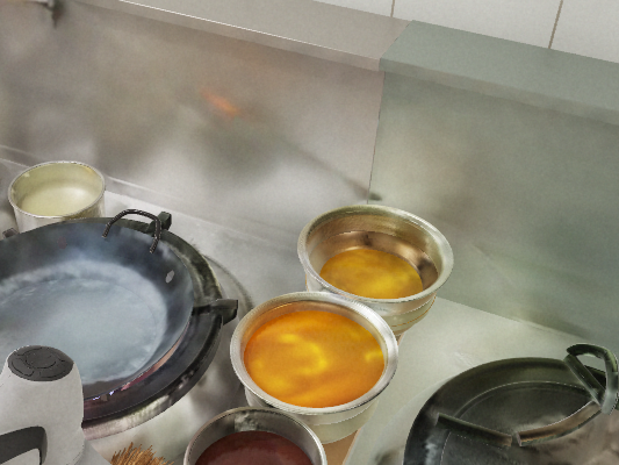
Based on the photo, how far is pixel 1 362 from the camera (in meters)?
1.249

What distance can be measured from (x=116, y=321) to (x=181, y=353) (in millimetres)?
136

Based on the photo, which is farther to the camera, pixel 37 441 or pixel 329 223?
pixel 329 223

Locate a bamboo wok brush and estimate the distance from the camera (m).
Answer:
[146, 459], 1.170 m

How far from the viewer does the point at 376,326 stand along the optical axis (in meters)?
1.275

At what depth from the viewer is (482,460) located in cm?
124.0

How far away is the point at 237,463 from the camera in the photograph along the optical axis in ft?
3.655

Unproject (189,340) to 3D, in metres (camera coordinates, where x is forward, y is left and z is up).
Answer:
(1.329, 0.204, -0.183)

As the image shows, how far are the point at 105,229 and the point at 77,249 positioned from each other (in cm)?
6.5

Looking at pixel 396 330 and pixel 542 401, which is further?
pixel 396 330

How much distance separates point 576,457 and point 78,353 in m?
0.837

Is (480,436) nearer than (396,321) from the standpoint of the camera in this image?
Yes

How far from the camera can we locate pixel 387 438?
128.1 cm

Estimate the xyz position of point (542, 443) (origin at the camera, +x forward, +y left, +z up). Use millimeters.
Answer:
(1293, -385, -348)

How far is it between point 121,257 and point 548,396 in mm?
792

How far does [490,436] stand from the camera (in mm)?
1217

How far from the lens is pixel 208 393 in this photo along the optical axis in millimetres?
1308

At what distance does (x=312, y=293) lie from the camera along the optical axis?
4.348 feet
